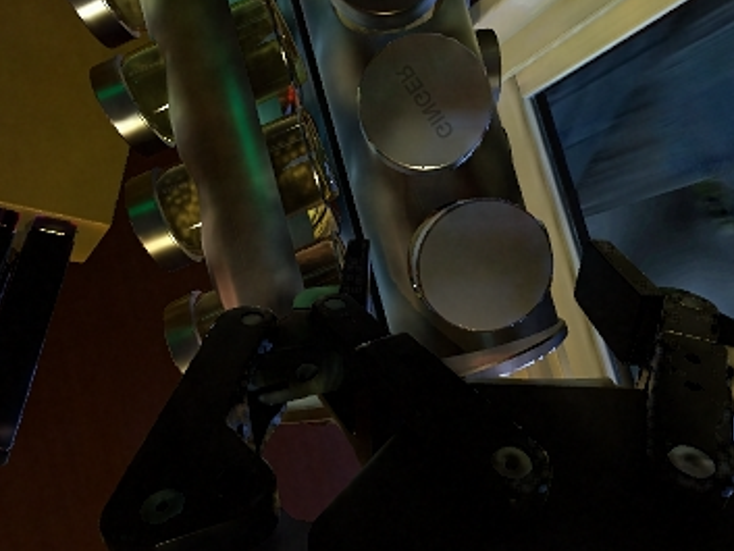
[request] how far away is the knife at (40, 273) from the camera in this shot
(Unit: inches) Round it. Just the number.
[reply] 10
[request] Which is nearer in depth, the surface at (121, 50) or the surface at (248, 213)?
[reply] surface at (248, 213)
[request] What's the camera depth reading for the surface at (36, 333)? (Unit: inches) Round it. Just the number.
[reply] 10
[request] What's the z-distance of the surface at (200, 46) from the camera? (Unit: inches) Round it. Just the number.
[reply] 8
